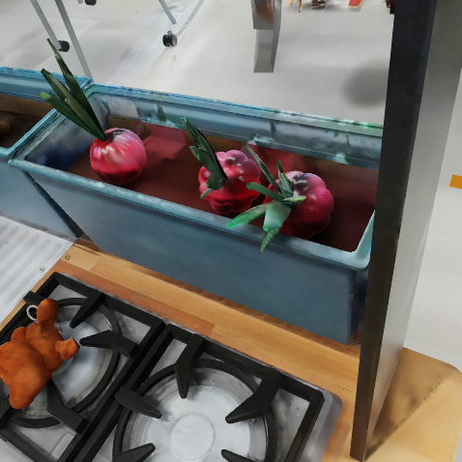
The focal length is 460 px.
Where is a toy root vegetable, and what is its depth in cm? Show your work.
Location: (110, 157)
Edges: (40, 70), (137, 177)
Size in pixels = √((137 - 40)² + (177 - 70)²) = 144 px
True size ≈ 9.1 cm
Distance from the camera = focal length × true size / size in pixels = 460 × 9.1 / 144 = 29.1 cm
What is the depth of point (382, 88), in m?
1.565
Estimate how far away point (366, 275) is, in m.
0.270
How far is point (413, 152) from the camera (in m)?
0.128
